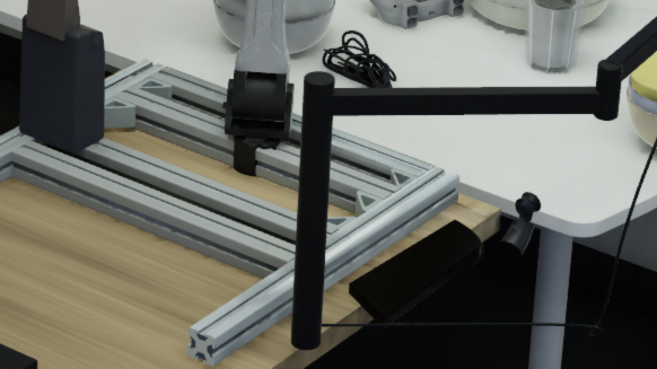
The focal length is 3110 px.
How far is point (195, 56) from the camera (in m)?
4.277
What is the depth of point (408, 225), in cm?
378.2
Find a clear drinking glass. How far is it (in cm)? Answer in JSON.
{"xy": [558, 1], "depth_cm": 423.7}
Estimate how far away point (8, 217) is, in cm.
376.9
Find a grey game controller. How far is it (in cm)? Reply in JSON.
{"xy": [413, 10], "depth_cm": 438.6}
